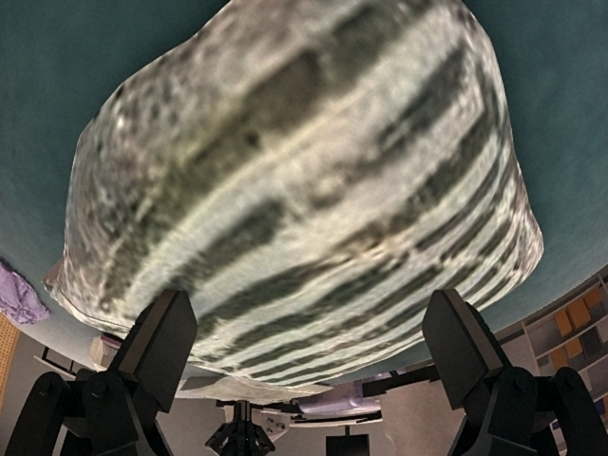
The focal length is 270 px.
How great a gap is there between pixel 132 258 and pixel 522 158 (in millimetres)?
159

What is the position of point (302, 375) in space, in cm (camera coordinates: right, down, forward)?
(-0.1, 9.9, 16.0)

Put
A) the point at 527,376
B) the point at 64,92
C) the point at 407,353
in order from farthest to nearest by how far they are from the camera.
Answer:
1. the point at 407,353
2. the point at 64,92
3. the point at 527,376

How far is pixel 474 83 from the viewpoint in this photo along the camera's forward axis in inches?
1.94

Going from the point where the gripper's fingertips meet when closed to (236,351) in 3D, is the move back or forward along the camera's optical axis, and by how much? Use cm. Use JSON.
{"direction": "forward", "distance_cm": 2.8}

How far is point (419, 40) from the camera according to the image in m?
0.041

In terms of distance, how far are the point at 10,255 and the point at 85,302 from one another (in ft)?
0.663

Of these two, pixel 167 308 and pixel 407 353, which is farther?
pixel 407 353

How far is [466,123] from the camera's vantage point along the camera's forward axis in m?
0.054

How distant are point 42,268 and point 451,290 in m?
0.306

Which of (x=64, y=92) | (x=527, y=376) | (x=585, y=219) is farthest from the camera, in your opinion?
(x=585, y=219)

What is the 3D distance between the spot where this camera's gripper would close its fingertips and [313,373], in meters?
0.094

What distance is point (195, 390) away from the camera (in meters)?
0.368

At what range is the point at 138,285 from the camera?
8.4cm

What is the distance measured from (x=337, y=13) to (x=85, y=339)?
53.1cm

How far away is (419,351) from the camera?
0.269m

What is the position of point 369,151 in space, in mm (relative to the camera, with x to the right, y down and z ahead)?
(13, -15, 51)

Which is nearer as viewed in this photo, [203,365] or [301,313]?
[301,313]

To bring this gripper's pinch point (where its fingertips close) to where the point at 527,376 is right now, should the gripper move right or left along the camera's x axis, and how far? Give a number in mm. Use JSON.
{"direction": "right", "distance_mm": 53}

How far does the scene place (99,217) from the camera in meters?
0.067

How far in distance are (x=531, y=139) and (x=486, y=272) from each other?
63 millimetres

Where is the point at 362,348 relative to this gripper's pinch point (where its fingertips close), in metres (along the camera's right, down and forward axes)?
(0.027, 0.035, 0.032)

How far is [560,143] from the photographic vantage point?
0.258ft

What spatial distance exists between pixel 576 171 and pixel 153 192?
0.624 ft

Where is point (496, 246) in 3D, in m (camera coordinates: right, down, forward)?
(0.081, 0.008, 0.091)

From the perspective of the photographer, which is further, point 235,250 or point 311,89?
point 235,250

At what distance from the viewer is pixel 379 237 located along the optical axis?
6.8 cm
